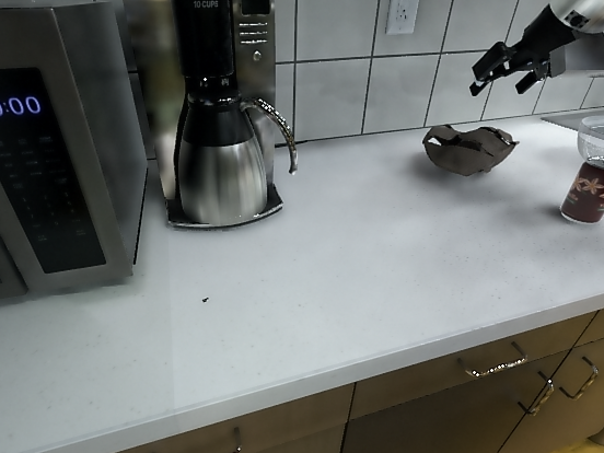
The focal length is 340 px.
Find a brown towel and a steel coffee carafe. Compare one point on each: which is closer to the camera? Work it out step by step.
Brown towel: pixel (485, 143), depth: about 66.7 cm
Steel coffee carafe: pixel (211, 158), depth: about 51.6 cm
Comparison: 51.6 < 66.7
Answer: steel coffee carafe
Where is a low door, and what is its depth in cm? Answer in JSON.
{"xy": [442, 425], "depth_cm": 62.2}
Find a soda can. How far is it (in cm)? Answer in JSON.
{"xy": [590, 181], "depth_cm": 55.0}
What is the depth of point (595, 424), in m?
0.936
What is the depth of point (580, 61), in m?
0.437
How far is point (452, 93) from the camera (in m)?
0.969
